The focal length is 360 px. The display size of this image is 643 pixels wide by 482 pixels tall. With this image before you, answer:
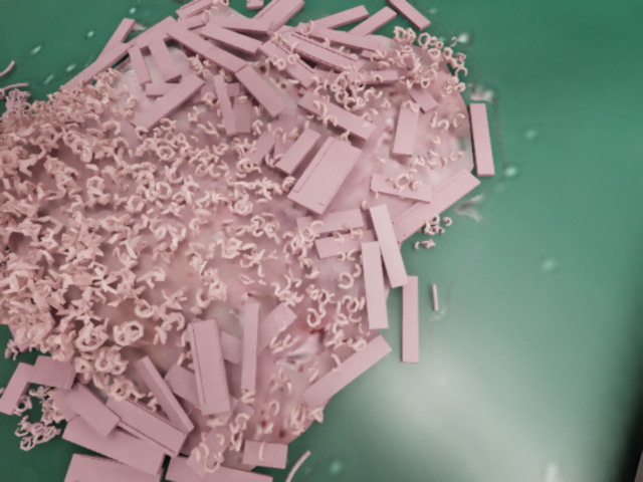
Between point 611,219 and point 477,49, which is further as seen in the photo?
point 477,49

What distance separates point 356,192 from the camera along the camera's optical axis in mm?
126

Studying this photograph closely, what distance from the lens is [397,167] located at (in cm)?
13.1

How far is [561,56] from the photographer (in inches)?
5.95

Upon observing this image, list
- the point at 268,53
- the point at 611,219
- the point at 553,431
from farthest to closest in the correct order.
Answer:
1. the point at 268,53
2. the point at 611,219
3. the point at 553,431

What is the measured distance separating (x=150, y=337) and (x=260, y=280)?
0.034m

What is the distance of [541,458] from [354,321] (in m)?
0.062

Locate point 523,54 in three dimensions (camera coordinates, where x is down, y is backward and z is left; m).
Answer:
(-0.079, -0.153, -0.086)

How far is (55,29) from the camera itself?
0.598ft

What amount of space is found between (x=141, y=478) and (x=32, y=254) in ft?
0.224

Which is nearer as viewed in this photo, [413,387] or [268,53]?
[413,387]

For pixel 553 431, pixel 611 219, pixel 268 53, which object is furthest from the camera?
pixel 268 53

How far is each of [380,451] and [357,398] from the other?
0.015 m

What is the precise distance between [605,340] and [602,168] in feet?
0.205

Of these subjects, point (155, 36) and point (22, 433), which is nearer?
point (22, 433)

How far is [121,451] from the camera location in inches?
4.02

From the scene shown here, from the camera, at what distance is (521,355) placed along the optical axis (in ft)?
0.356

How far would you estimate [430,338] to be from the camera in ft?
0.368

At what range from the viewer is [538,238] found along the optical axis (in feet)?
0.400

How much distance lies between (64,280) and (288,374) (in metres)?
0.065

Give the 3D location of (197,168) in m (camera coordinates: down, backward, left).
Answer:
(-0.024, -0.119, 0.041)

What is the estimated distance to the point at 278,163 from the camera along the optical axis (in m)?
0.121

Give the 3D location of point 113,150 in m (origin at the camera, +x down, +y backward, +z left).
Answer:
(-0.029, -0.116, 0.067)
